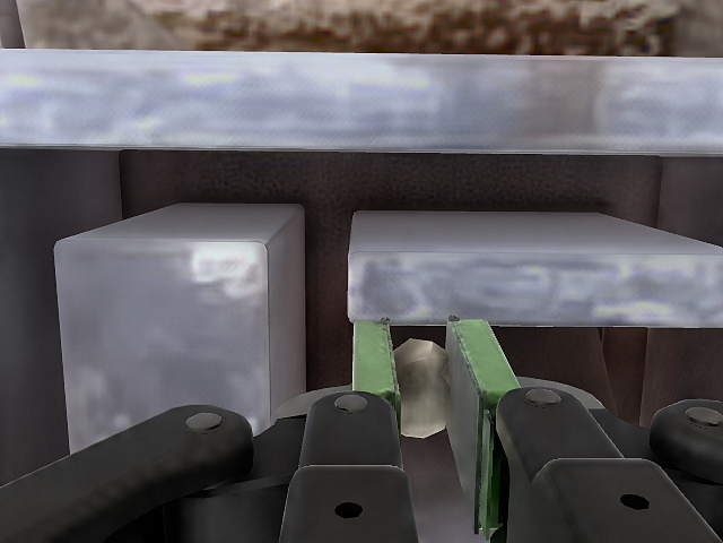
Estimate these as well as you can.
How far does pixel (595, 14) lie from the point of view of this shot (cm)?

24.7 centimeters.

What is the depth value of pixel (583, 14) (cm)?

24.7 centimeters.

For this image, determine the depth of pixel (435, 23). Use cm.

25.1 centimeters.

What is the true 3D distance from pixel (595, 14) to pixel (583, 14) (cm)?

0.5 centimeters.

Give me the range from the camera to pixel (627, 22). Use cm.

24.8 centimeters.

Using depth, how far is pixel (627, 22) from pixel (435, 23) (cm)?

7.2 centimeters.

